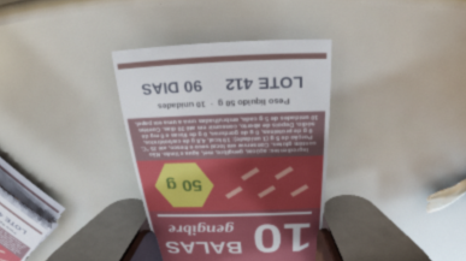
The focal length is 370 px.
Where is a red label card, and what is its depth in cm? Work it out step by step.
Pixel: (236, 113)
Opposite edges: (131, 153), (327, 153)
Size in the image = 327 - 131 = 196 px
True size ~ 6.7 cm
Depth = focal length * true size / size in the image = 370 * 6.7 / 196 = 12.6 cm
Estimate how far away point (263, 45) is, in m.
0.106
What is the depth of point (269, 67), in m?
0.109
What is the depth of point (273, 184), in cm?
12.9
